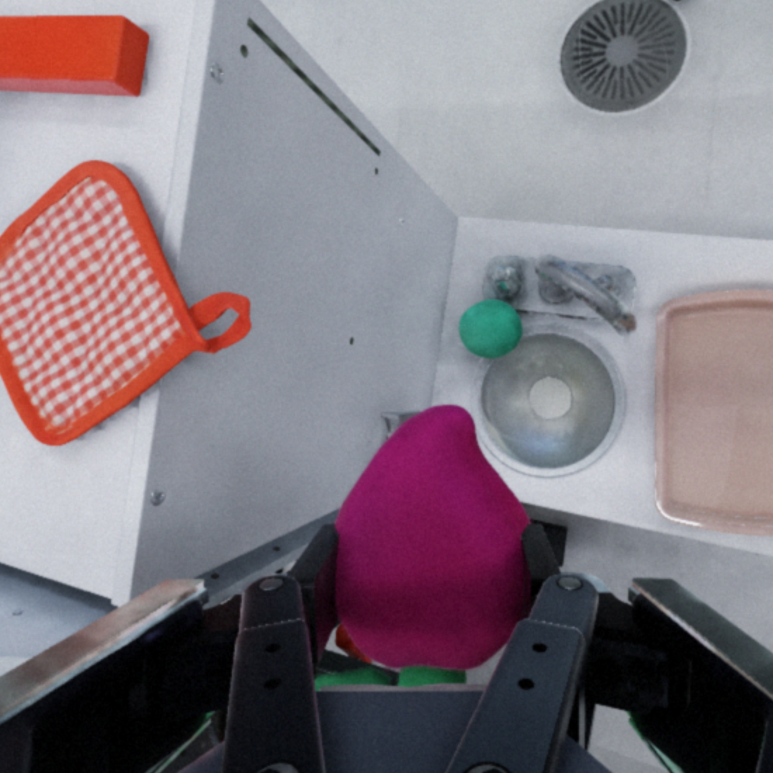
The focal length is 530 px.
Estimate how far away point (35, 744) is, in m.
0.077
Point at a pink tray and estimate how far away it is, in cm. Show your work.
Position in the image: (717, 433)
Endpoints: (746, 289), (746, 535)
Size in the image = 535 − 289 = 246 px
True size ≈ 22.2 cm
Depth = focal length × true size ÷ size in the image = 530 × 22.2 ÷ 246 = 47.8 cm
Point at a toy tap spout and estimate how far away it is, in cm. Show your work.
Position in the image: (617, 314)
Endpoints: (535, 263), (637, 324)
Size in the image = √((637 − 535)² + (324 − 263)²) = 119 px
True size ≈ 9.6 cm
Depth = focal length × true size ÷ size in the image = 530 × 9.6 ÷ 119 = 42.8 cm
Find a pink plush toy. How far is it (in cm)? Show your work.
Position in the image: (436, 522)
Endpoints: (338, 541), (522, 562)
Size in the image = √((522 − 338)² + (562 − 541)²) = 185 px
True size ≈ 5.0 cm
Depth = focal length × true size ÷ size in the image = 530 × 5.0 ÷ 185 = 14.3 cm
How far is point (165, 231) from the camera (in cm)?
23.2
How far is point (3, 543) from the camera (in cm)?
25.3
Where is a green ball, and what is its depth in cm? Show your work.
Position in the image: (484, 336)
Endpoints: (461, 339), (521, 319)
Size in the image = √((521 − 461)² + (339 − 319)²) = 63 px
True size ≈ 6.5 cm
Depth = focal length × true size ÷ size in the image = 530 × 6.5 ÷ 63 = 54.7 cm
